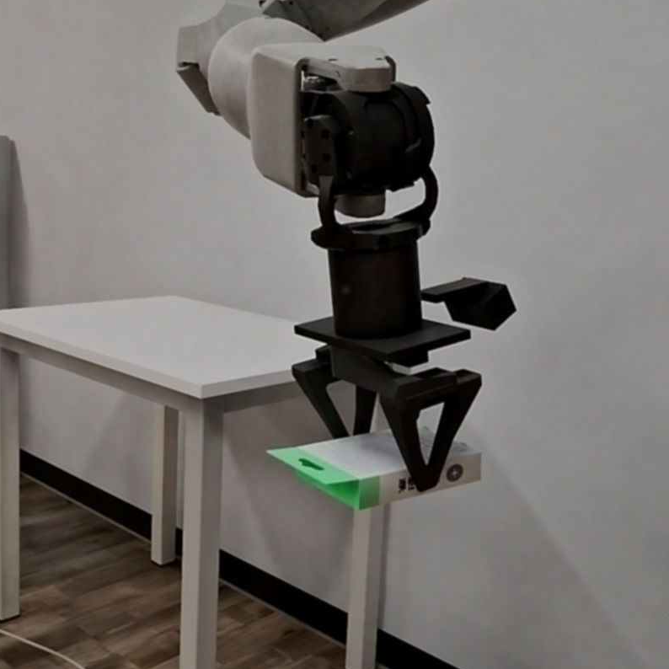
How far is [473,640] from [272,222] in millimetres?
1066

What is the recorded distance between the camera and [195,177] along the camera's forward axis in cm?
239.8

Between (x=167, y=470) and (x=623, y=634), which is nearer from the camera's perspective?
(x=623, y=634)

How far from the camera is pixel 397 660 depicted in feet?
6.79

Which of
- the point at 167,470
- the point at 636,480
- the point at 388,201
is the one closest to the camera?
the point at 636,480

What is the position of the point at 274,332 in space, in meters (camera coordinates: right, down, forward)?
(-0.137, -0.005, 2.025)

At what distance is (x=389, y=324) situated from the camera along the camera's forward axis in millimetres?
548

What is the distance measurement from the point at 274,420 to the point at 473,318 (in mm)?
1692

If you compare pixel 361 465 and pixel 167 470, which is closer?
pixel 361 465

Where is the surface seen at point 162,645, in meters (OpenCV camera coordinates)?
(-0.408, 0.735, 2.134)

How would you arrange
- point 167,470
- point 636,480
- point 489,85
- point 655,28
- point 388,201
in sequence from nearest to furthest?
1. point 655,28
2. point 636,480
3. point 489,85
4. point 388,201
5. point 167,470

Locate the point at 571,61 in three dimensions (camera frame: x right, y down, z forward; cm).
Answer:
(43.4, -49.9, 162.8)

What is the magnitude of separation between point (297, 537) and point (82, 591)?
0.61 meters

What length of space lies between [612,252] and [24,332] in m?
1.22

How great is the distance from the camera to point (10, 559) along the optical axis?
7.155ft

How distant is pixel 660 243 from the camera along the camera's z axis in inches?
61.15

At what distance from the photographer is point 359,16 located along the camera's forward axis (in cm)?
87.2

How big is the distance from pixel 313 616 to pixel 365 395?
5.727 ft

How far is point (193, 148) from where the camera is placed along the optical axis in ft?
7.85

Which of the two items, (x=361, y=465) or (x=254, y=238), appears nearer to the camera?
(x=361, y=465)

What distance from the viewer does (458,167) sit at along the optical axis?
181.9 cm

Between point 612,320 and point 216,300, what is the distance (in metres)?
1.12

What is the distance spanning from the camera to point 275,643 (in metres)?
2.17
